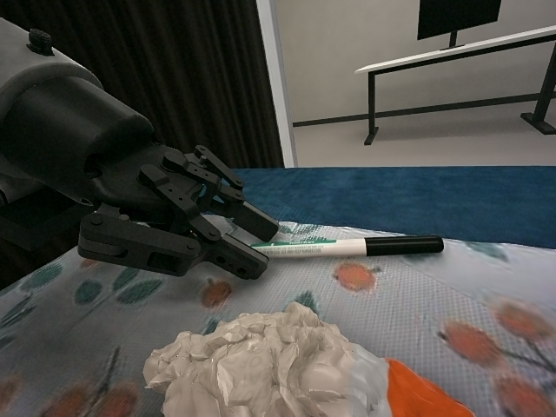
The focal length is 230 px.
Give me the range from the camera to pixel [350, 316]. Reply in plain English.
=> Depth: 5 in.
In the actual world, pixel [514, 366] is how far from pixel [416, 282]? Reply in plain English.
=> That's roughly 2 in.
In this photo, does pixel [3, 10] lie less than 8 in from the point the shot was taken from? Reply YES or NO.
=> NO.
Please determine how far apart pixel [350, 316] and pixel [3, 10] are. Reply in plain English.
=> My estimate is 27 in.
Where along the depth axis is pixel [496, 406], counting from the camera? Reply in plain English.
=> Maybe 4 in.
Say the depth of pixel [416, 282]. Reply in plain English.
=> It's about 6 in away.
Camera-to-pixel [175, 75] range? Reply in plain English.
=> Close to 21 in.
